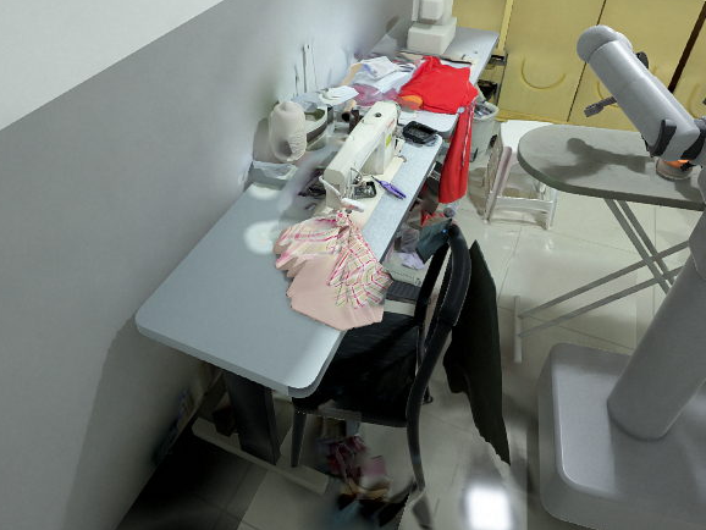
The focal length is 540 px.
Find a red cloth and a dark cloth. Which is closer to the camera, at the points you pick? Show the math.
Red cloth: at (430, 88), depth ~ 214.5 cm
Dark cloth: at (472, 340), depth ~ 137.4 cm
Depths: 137.4 < 214.5
Closer to the camera: dark cloth
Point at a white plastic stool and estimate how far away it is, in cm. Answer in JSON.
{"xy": [506, 136], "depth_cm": 255.1}
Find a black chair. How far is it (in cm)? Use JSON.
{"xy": [390, 362], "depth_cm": 160.0}
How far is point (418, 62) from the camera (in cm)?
220.9
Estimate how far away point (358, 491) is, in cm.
171.9
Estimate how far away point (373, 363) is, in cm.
159.8
